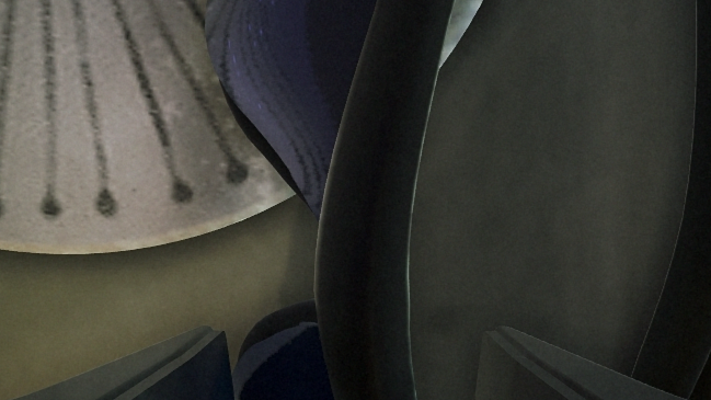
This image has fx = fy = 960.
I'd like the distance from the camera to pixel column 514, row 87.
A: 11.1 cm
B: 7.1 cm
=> A: 11.1 cm
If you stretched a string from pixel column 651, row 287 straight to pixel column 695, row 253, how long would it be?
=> 1.6 cm
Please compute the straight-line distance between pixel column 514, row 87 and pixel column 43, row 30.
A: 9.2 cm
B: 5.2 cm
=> B: 5.2 cm
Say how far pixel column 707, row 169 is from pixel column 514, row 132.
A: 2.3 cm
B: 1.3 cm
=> A: 2.3 cm
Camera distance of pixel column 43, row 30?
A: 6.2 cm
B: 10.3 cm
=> B: 10.3 cm
